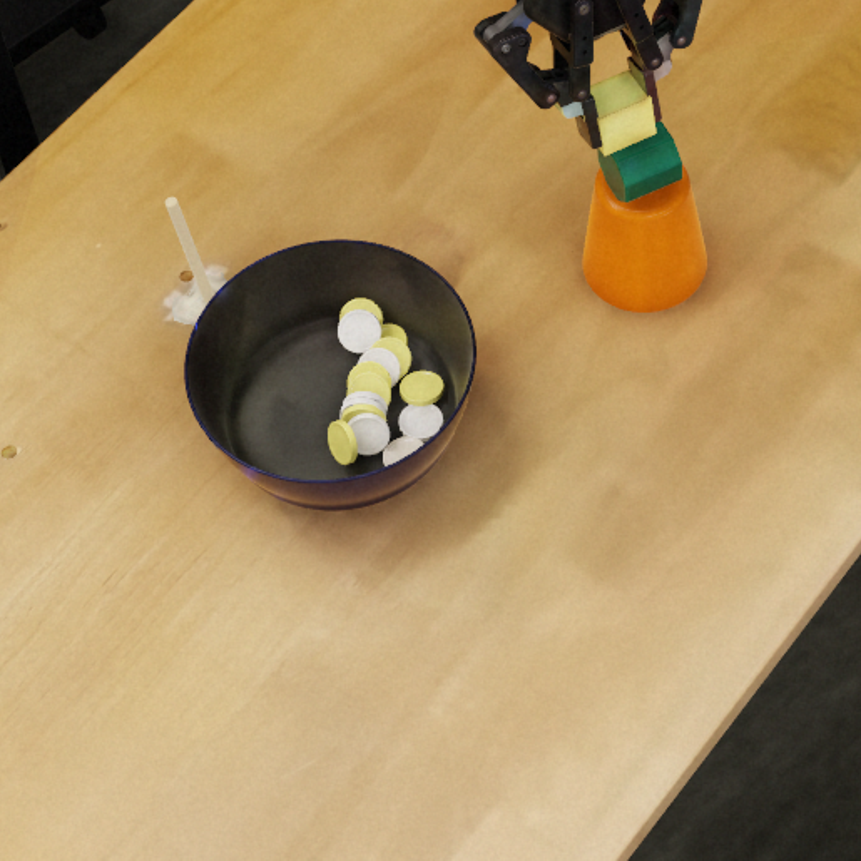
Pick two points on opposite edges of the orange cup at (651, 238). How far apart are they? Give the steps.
Physical size ≈ 7.1 cm
Opposite edges: (585, 243), (701, 236)
Size in pixels = √((701 - 585)² + (243 - 236)²) = 116 px
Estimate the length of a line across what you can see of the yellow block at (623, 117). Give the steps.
Physical size ≈ 4.1 cm
Opposite edges: (617, 73), (628, 145)
Size in pixels = √((628 - 617)² + (145 - 73)²) = 73 px
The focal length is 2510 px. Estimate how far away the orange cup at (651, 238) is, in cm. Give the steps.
Depth = focal length × physical size / size in pixels = 2510 × 7.1 / 116 = 153.6 cm
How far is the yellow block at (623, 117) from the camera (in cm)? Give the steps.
Depth = focal length × physical size / size in pixels = 2510 × 4.1 / 73 = 141.0 cm
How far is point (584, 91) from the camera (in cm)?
139.3
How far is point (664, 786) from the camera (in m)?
1.351
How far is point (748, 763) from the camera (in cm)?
216.2
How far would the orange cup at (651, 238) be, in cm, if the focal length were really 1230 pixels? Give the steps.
Depth = focal length × physical size / size in pixels = 1230 × 7.1 / 116 = 75.3 cm
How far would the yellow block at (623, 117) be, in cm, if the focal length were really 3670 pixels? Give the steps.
Depth = focal length × physical size / size in pixels = 3670 × 4.1 / 73 = 206.1 cm
